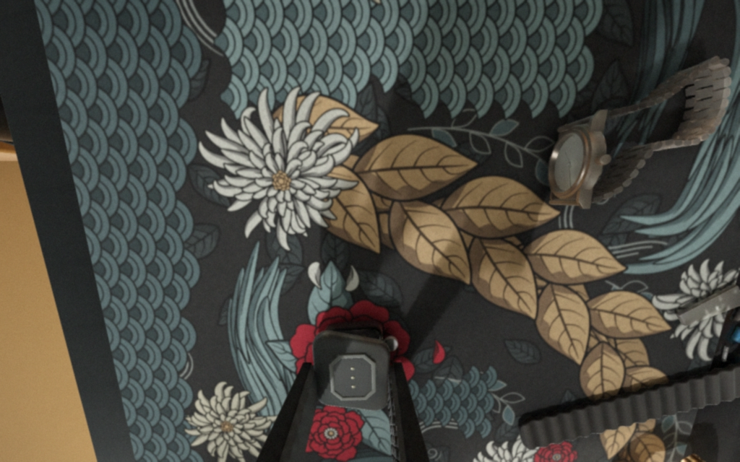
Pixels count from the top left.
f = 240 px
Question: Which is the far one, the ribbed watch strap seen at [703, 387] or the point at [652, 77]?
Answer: the ribbed watch strap seen at [703, 387]

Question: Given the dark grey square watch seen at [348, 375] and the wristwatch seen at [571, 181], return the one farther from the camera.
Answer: the dark grey square watch

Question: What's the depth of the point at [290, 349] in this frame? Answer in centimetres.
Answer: 13.5 cm

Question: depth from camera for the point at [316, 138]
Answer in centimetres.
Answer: 11.5 cm

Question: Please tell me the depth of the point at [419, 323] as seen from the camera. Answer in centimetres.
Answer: 13.2 cm

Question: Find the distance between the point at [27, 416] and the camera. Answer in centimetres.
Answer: 103.0 cm

